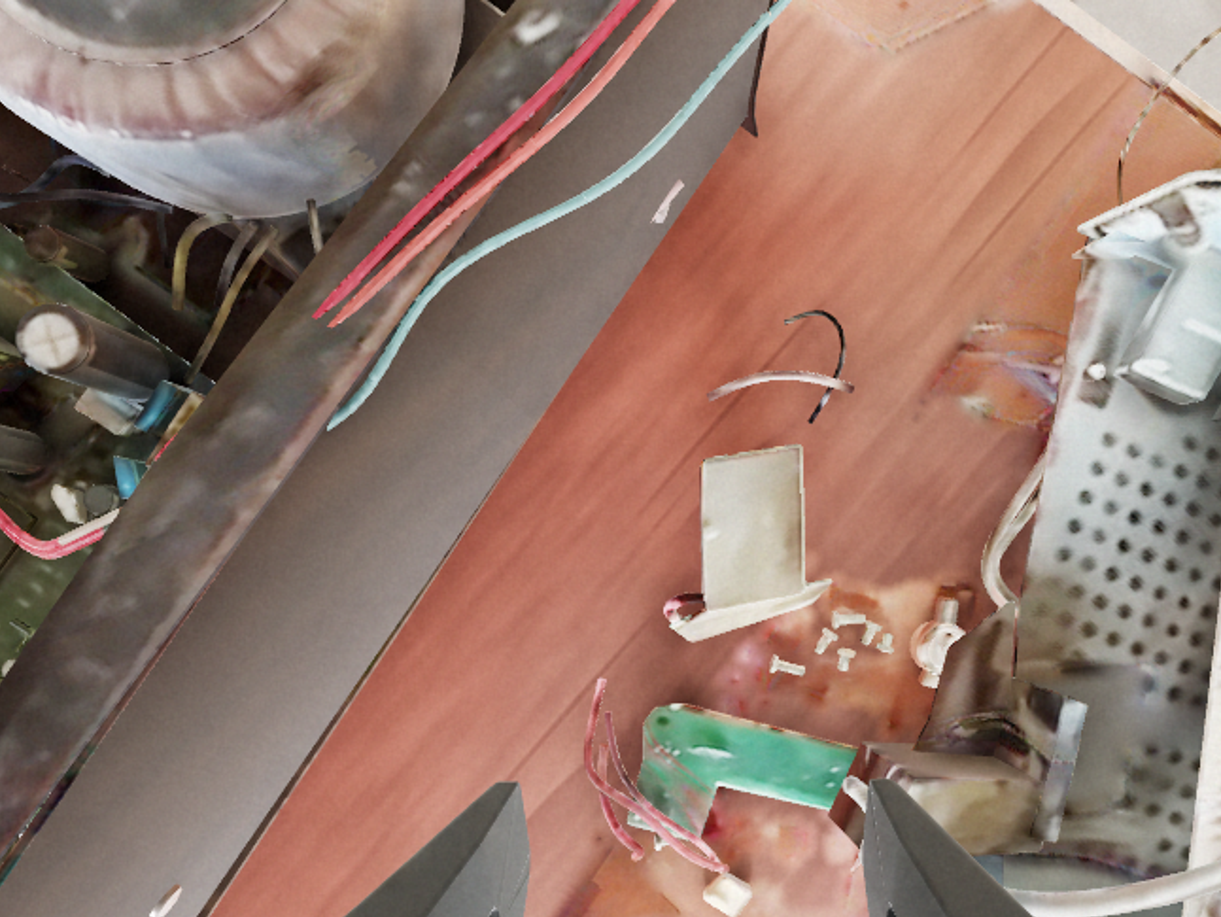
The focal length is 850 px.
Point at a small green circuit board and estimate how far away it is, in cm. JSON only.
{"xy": [785, 761], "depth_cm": 25.8}
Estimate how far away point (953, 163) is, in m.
0.275
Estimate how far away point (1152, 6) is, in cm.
39.8
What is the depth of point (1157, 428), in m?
0.219
